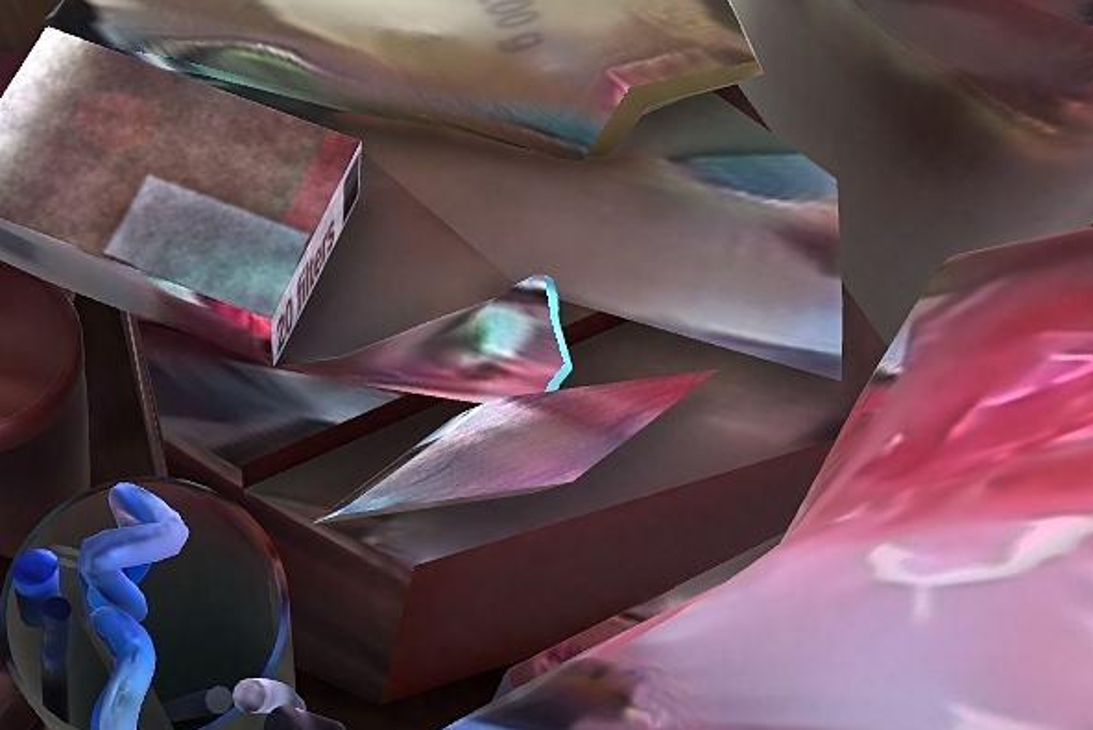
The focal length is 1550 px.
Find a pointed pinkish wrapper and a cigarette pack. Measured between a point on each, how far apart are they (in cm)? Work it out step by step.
Pointed pinkish wrapper: pixel (540, 433), depth ≈ 35.7 cm
Cigarette pack: pixel (222, 169), depth ≈ 36.6 cm
Gap in the image plane ≈ 9.7 cm
Depth gap = 36.6 − 35.7 = 0.9 cm
Total distance = √(gap in the image plane² + depth gap²) = √(9.7² + 0.9²) = 9.7 cm
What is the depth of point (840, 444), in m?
0.38
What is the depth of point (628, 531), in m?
0.40
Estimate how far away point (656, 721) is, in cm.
30.8
